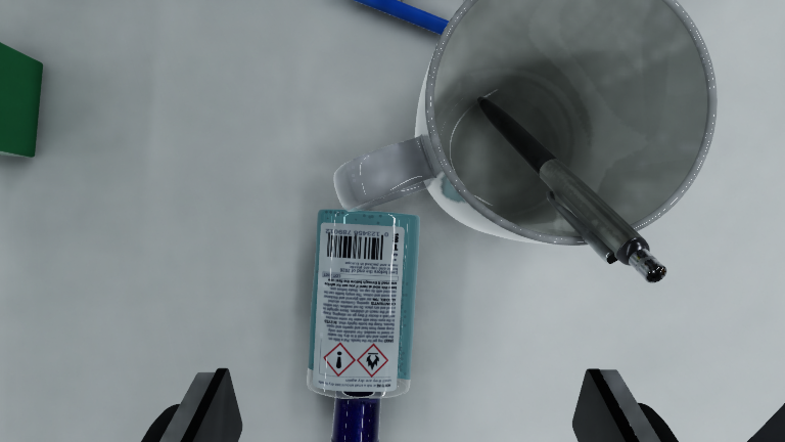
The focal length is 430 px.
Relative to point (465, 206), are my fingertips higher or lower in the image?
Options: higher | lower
lower

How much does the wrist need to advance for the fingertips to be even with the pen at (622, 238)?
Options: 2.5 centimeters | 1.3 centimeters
1.3 centimeters

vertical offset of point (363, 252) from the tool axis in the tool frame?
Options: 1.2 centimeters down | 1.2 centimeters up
1.2 centimeters down

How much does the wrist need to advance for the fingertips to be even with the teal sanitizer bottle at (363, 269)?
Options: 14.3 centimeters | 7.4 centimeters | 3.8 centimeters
7.4 centimeters

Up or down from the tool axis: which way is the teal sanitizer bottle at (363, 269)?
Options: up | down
down

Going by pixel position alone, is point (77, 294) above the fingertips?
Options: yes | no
yes

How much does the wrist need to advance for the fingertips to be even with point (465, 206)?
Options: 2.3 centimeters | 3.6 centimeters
3.6 centimeters

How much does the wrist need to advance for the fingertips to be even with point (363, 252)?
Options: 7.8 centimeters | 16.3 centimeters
7.8 centimeters

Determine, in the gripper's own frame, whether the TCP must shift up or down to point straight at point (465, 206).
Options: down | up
up

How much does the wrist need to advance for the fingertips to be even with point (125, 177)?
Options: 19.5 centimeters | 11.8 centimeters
11.8 centimeters

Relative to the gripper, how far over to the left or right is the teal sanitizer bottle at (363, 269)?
1.7 centimeters to the left

